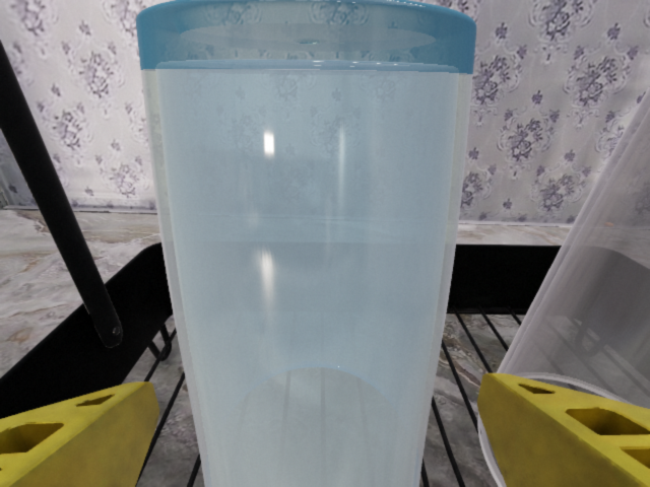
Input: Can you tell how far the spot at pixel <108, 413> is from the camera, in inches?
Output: 2.7
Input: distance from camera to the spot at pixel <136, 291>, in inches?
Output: 6.7
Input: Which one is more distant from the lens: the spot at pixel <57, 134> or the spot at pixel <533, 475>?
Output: spot at pixel <57, 134>
